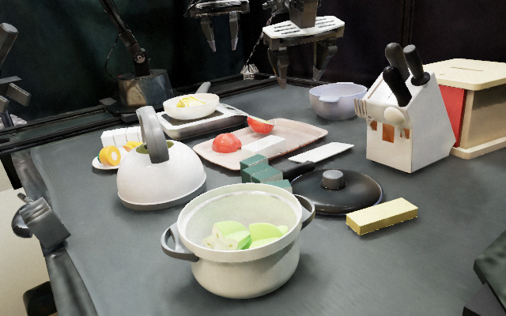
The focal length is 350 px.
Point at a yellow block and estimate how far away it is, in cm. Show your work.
Location: (371, 215)
Edge pixels: (348, 225), (415, 206)
Size in pixels = √((415 - 348)² + (225 - 206)²) = 70 px
Physical size ≈ 7.9 cm
Depth = focal length × physical size / size in pixels = 350 × 7.9 / 70 = 39.5 cm
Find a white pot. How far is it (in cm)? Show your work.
Location: (189, 231)
Edge pixels: (178, 216), (298, 258)
Size in pixels = √((298 - 178)² + (258 - 216)²) = 127 px
Physical size ≈ 12.0 cm
Depth = focal length × physical size / size in pixels = 350 × 12.0 / 127 = 33.1 cm
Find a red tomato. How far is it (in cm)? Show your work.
Location: (224, 139)
Edge pixels: (212, 143), (241, 143)
Size in pixels = 241 - 212 = 29 px
Physical size ≈ 5.2 cm
Depth = focal length × physical size / size in pixels = 350 × 5.2 / 29 = 62.8 cm
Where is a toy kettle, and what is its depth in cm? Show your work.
Location: (158, 174)
Edge pixels: (119, 197), (178, 142)
Size in pixels = √((178 - 119)² + (197 - 142)²) = 81 px
Physical size ≈ 10.9 cm
Depth = focal length × physical size / size in pixels = 350 × 10.9 / 81 = 47.1 cm
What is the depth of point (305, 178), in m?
0.483
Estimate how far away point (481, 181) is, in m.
0.456
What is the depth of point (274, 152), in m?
0.586
